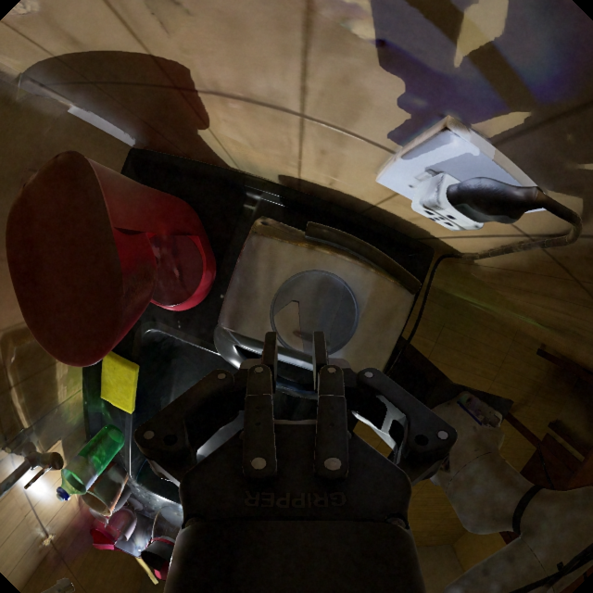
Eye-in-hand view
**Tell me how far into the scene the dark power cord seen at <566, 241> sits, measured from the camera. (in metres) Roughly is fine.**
About 0.10 m

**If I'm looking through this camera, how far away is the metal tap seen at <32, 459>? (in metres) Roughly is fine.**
About 0.23 m

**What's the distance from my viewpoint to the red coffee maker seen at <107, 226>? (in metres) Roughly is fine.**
About 0.16 m

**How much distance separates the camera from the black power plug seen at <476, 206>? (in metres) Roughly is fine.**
About 0.11 m

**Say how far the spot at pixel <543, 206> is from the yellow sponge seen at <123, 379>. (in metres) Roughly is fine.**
About 0.57 m

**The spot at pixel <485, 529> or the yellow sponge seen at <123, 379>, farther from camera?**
The yellow sponge seen at <123, 379>

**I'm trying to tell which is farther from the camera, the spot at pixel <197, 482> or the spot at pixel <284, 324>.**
The spot at pixel <284, 324>

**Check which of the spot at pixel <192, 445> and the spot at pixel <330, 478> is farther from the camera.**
The spot at pixel <192, 445>

